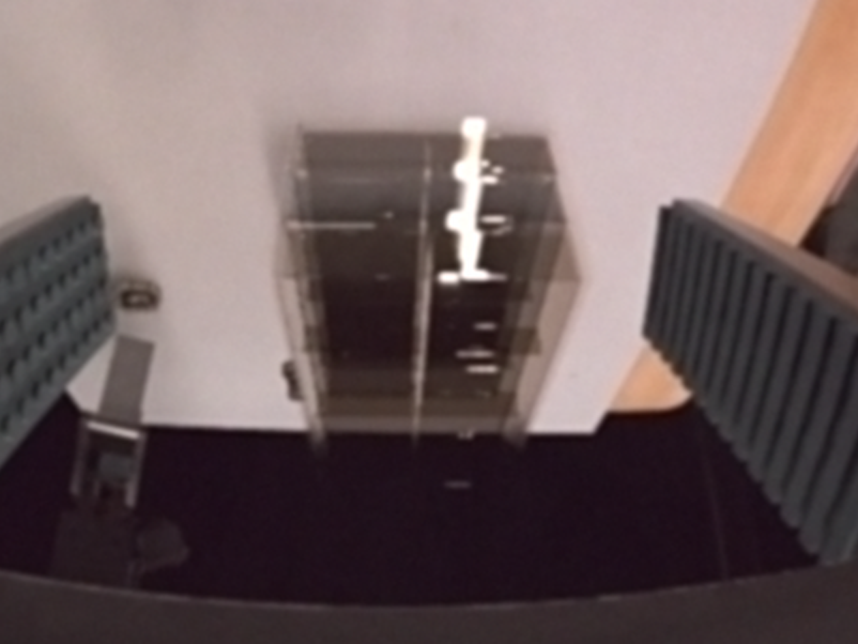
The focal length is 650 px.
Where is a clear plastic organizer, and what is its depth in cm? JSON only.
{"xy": [399, 279], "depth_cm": 25.8}
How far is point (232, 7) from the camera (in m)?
0.264
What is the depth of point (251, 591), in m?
1.302
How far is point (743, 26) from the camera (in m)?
0.264
